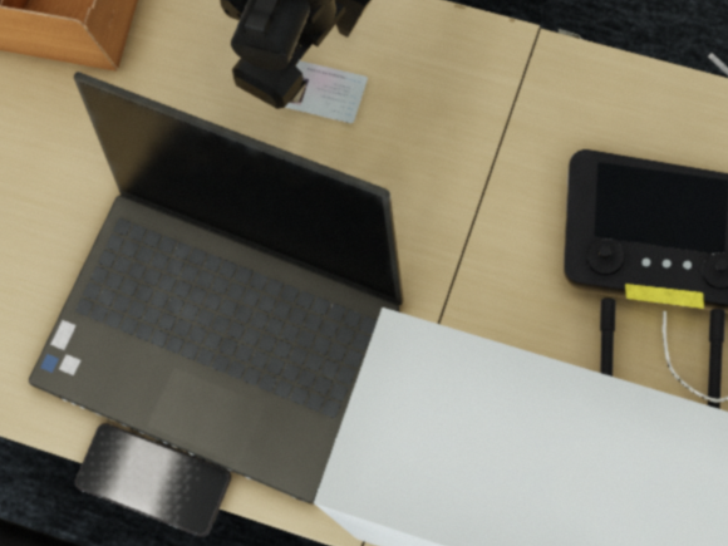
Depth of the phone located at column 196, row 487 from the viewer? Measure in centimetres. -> 189 cm
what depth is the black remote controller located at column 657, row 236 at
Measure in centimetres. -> 185 cm
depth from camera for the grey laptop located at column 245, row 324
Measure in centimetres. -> 192 cm
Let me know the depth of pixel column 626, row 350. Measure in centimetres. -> 187 cm
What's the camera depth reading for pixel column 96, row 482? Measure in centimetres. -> 191 cm
